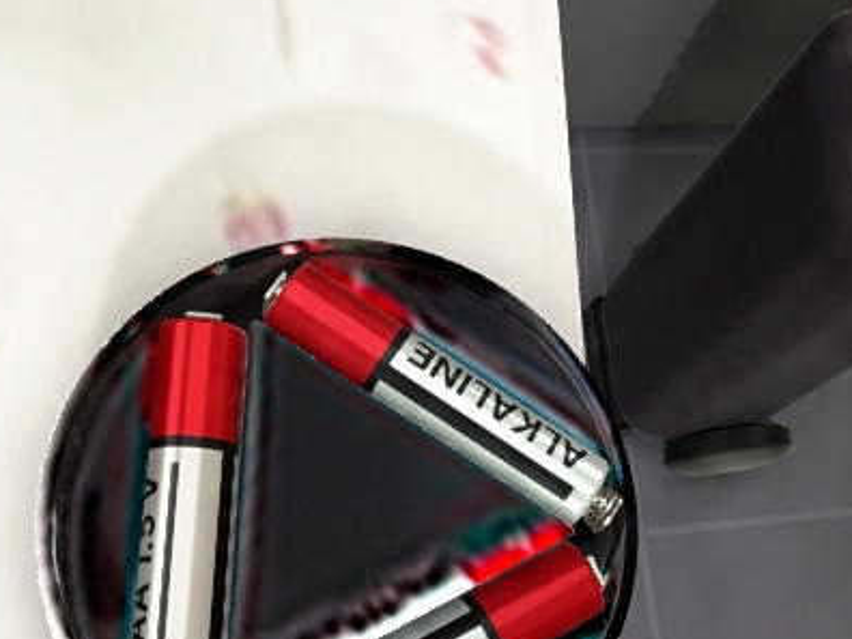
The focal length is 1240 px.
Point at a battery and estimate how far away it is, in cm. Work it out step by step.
Position in the image: (510, 424)
Edges: (277, 288), (593, 498)
Size in pixels = √((593 − 277)² + (498 − 288)²) = 379 px
True size ≈ 4.3 cm
Distance = focal length × true size / size in pixels = 1240 × 4.3 / 379 = 14.1 cm
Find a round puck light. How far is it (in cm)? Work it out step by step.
Position in the image: (334, 549)
Edges: (34, 533), (639, 533)
Size in pixels = 639 − 34 = 605 px
True size ≈ 6.7 cm
Distance = focal length × true size / size in pixels = 1240 × 6.7 / 605 = 13.7 cm
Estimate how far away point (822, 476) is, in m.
1.420
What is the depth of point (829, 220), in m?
0.833
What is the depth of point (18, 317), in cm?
15.3
